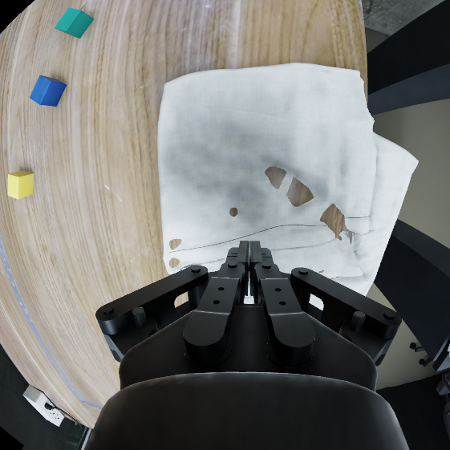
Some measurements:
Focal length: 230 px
<question>You're looking through the wrist camera. How would you move to aim straight at the blue cube @ [47, 97] (inches)? Roughly is fine.</question>
<answer>left by 7, up by 6</answer>
<question>You're looking through the wrist camera. How would you move to aim straight at the white cloth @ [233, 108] (inches)? Roughly is fine.</question>
<answer>left by 0, up by 4</answer>
<question>You're looking through the wrist camera. How would you move to aim straight at the yellow cube @ [20, 180] (inches)? Roughly is fine.</question>
<answer>left by 9, up by 3</answer>
<question>You're looking through the wrist camera. How would you move to aim straight at the point at [164, 191] (inches)? Roughly is fine.</question>
<answer>left by 3, up by 2</answer>
<question>You're looking through the wrist camera. How would you move to aim straight at the point at [10, 289] (inches)? Roughly is fine.</question>
<answer>left by 16, down by 3</answer>
<question>You're looking through the wrist camera. How would you move to aim straight at the point at [315, 143] (inches)? Roughly is fine.</question>
<answer>right by 2, up by 3</answer>
<question>What advance is still needed to bring the fingertips level with the yellow cube @ [20, 180] (inches)? Roughly is fine. Leave out the unit.</question>
<answer>1</answer>
